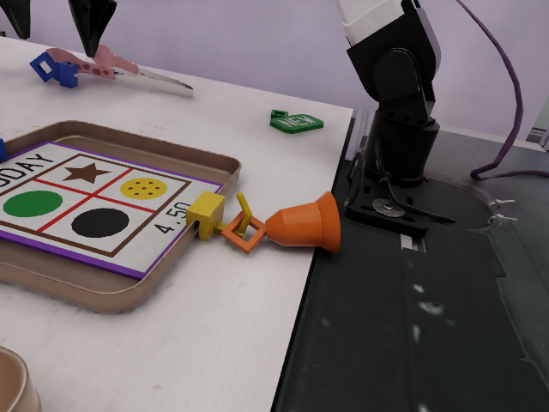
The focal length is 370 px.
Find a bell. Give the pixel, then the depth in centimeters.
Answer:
(318, 219), 24.7 centimeters

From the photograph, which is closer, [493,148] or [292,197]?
[292,197]

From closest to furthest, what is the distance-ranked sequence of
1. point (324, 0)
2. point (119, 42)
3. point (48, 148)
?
point (48, 148) < point (324, 0) < point (119, 42)

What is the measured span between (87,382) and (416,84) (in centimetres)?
29.8

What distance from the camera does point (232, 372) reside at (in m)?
0.177

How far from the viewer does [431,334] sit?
8.34 inches

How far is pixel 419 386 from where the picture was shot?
182 millimetres

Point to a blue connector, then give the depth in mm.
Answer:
(66, 69), 491 mm

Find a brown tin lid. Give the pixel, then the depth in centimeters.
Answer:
[97, 296], 18.6 centimeters

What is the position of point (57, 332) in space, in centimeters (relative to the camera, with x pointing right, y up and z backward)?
(-10.7, -6.3, -18.2)

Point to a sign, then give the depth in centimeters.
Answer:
(303, 124), 49.2 centimeters

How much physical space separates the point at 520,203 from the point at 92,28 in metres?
0.548

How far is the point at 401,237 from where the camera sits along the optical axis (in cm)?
30.3

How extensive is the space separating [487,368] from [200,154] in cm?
27.6

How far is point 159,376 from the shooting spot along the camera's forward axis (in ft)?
0.557

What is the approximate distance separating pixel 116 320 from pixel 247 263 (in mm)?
86

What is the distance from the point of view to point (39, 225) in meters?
0.242

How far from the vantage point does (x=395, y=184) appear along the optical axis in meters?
0.360

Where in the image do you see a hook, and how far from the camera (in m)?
[208, 221], 0.246 m

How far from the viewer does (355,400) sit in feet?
0.573

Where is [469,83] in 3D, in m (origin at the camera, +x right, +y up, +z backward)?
(0.318, 0.199, -0.598)

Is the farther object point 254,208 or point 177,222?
point 254,208
